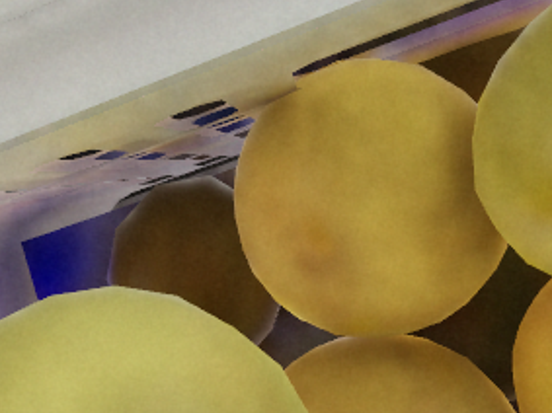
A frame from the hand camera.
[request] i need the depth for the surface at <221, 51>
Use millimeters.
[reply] 97
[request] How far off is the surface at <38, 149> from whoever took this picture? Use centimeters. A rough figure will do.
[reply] 11
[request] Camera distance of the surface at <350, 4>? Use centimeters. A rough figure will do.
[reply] 10
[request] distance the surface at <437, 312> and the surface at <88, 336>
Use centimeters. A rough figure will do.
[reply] 10
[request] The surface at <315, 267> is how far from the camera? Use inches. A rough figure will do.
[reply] 6
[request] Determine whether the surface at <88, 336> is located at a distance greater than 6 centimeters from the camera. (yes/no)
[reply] Yes.
